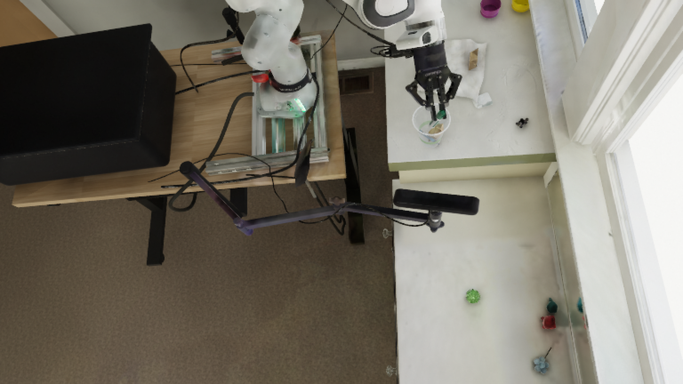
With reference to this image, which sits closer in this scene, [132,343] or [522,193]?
[522,193]

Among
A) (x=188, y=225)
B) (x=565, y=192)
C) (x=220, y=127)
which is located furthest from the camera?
(x=188, y=225)

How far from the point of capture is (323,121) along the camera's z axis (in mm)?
1595

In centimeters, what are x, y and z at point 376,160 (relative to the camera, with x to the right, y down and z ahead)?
(18.5, -16.6, 249.3)

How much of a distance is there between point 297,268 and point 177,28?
1.383 metres

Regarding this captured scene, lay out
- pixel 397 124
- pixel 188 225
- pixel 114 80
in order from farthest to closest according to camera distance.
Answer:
pixel 188 225, pixel 114 80, pixel 397 124

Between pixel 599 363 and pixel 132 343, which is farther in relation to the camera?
pixel 132 343

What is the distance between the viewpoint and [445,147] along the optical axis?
4.199 ft

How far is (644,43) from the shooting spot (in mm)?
807

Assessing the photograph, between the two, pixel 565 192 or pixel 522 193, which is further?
pixel 522 193

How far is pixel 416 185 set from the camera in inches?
58.21

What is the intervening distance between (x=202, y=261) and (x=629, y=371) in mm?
1971

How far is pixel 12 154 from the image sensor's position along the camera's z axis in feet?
4.767

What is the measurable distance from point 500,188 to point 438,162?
0.886 feet

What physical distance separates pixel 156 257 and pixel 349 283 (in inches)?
37.96

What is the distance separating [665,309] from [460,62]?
797mm

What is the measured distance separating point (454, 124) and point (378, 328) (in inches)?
47.27

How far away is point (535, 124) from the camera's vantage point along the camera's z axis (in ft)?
4.143

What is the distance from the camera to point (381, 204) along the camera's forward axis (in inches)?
94.32

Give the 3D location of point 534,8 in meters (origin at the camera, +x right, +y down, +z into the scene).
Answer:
(0.536, -0.509, 1.312)

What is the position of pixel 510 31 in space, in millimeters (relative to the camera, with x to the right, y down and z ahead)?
(493, -470, 1385)

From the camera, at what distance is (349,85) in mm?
2692

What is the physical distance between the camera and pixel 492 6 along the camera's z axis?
4.663 ft
